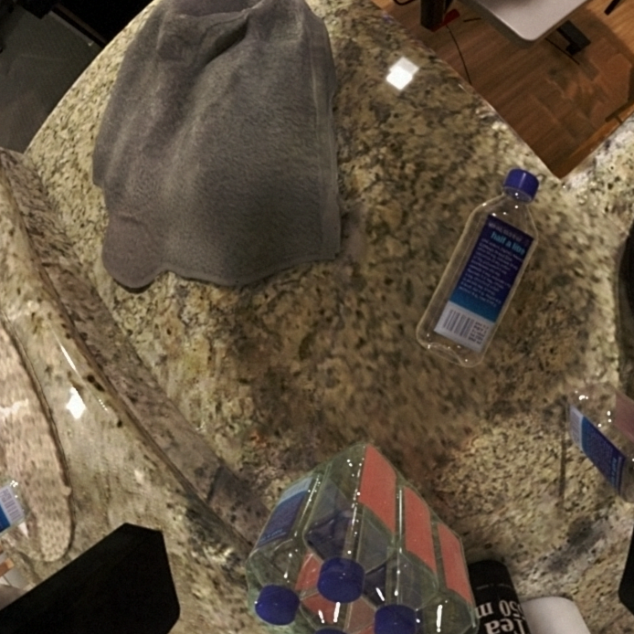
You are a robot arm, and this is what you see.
Query: What's the spatial distance between pixel x=265, y=480 and the grey towel @ x=227, y=70?
Options: 0.780 metres | 0.433 metres
Result: 0.433 metres
Query: How far does the camera sit from the grey towel @ x=227, y=70?
Options: 0.151 metres | 0.649 metres | 0.313 metres | 1.346 metres
Result: 0.313 metres
Query: What distance separates pixel x=196, y=382 from the camera?
Options: 0.409 metres | 0.086 metres | 0.039 metres | 0.187 metres
Result: 0.409 metres
Query: Which is further off, pixel x=265, y=480 or pixel x=514, y=349?
Options: pixel x=514, y=349 | pixel x=265, y=480
Result: pixel x=265, y=480
Query: closer one? pixel x=245, y=333 / pixel x=508, y=76
Options: pixel x=245, y=333 | pixel x=508, y=76
Result: pixel x=245, y=333
Query: Quick check: how far is pixel x=204, y=479 from pixel x=245, y=333?
Options: 0.271 metres | 0.162 metres
Result: 0.162 metres
Query: What depth would a depth sensor at the camera report for pixel x=512, y=621?
Options: 0.471 metres | 0.260 metres | 0.143 metres
Result: 0.260 metres
